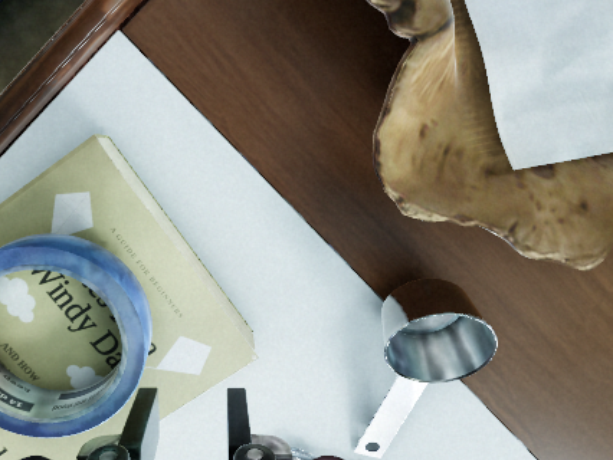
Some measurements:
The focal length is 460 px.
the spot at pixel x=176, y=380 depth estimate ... 9 inches
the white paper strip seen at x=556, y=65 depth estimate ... 10 inches
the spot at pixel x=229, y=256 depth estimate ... 10 inches
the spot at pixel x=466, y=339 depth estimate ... 11 inches
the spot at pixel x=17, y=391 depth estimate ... 8 inches
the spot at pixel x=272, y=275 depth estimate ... 10 inches
